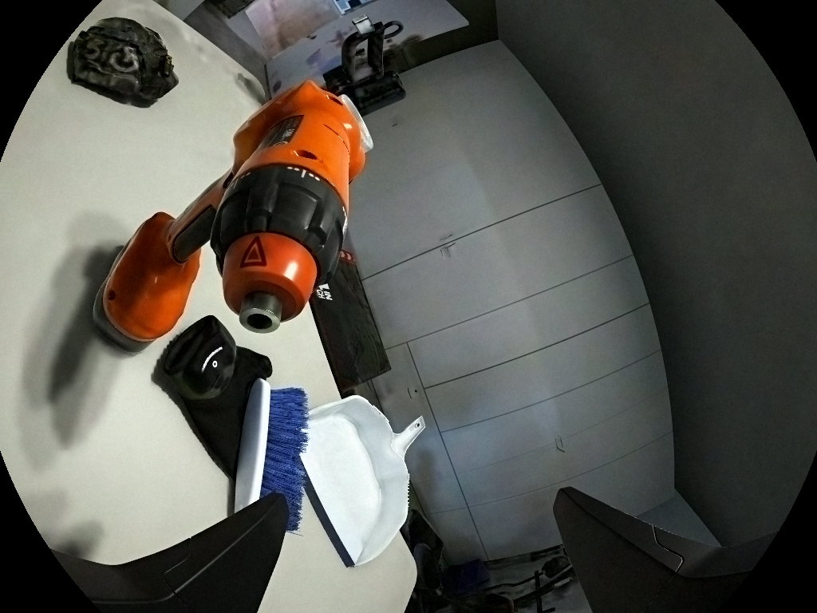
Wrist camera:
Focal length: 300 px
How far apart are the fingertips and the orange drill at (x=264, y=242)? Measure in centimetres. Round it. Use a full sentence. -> Right now, the orange drill at (x=264, y=242) is 9 centimetres from the gripper tips.
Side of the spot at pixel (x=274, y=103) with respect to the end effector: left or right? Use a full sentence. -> With the gripper as reference, the spot at pixel (x=274, y=103) sits to the left.
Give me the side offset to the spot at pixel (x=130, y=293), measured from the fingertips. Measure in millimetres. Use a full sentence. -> In the left-right direction, the spot at pixel (x=130, y=293) is displaced from the claw by 209 millimetres to the left.
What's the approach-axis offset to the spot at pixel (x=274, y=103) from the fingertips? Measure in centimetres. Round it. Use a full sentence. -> The forward distance from the fingertips along the gripper's axis to the spot at pixel (x=274, y=103) is 6 centimetres.
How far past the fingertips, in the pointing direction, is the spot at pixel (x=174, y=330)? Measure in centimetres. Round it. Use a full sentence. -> Only counting the approach direction, the spot at pixel (x=174, y=330) is forward of the fingertip plane by 17 centimetres.
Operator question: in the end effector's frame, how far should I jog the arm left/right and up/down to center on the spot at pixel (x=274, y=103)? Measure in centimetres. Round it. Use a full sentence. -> It's 8 centimetres to the left and 16 centimetres up in the gripper's frame.
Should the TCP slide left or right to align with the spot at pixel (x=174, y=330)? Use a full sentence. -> With respect to the fingers, the spot at pixel (x=174, y=330) is located on the left.
